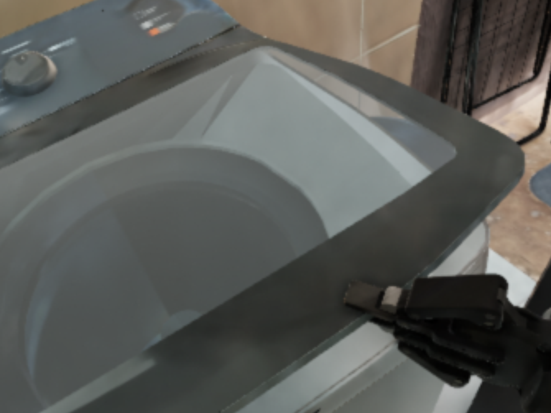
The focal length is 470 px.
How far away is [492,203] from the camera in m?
0.423

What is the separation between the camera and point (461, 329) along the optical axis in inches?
13.03

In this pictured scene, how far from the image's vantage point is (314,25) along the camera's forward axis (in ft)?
3.936

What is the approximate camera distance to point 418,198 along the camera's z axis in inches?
17.00

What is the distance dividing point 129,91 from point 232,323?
1.352ft

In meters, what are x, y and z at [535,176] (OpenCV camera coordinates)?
(0.927, -0.103, 1.876)

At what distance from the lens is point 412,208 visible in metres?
0.425

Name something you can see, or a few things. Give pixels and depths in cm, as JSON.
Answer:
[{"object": "grey dial", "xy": [20, 71], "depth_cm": 64.0}, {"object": "washing machine lid", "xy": [145, 224], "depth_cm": 43.7}]

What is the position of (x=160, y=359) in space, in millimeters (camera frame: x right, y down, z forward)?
(-90, 116, 344)

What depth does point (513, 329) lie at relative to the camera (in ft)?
1.010

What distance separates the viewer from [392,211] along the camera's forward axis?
42.4 centimetres

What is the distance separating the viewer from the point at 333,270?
1.273ft
